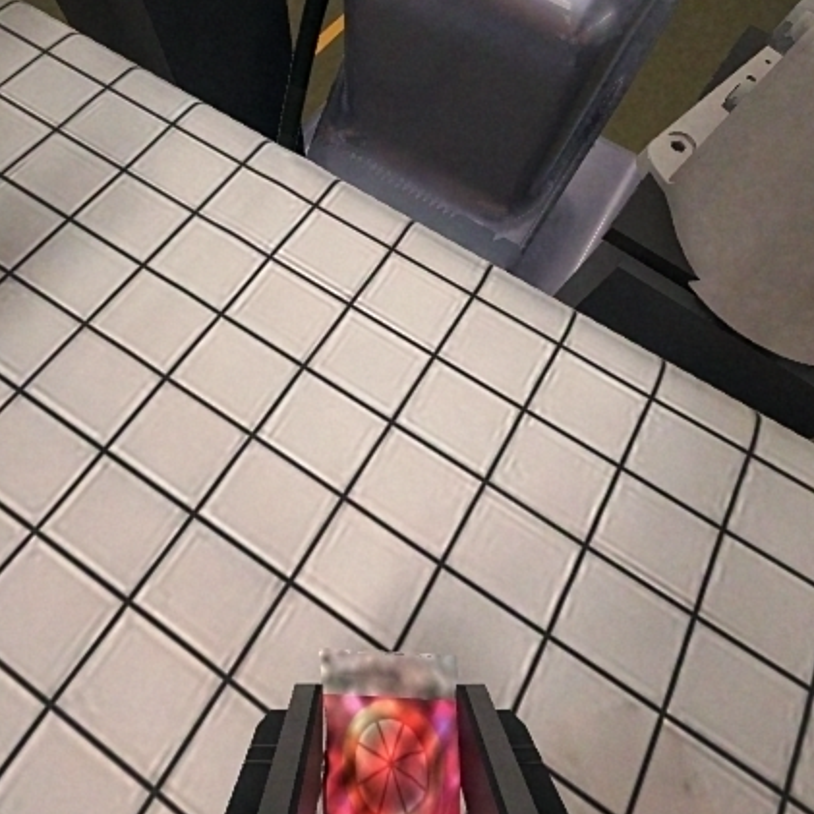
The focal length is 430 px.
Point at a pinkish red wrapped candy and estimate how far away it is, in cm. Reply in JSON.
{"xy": [366, 774], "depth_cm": 10.0}
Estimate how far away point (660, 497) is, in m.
0.187
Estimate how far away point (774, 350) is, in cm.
20.9
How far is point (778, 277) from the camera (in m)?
0.190
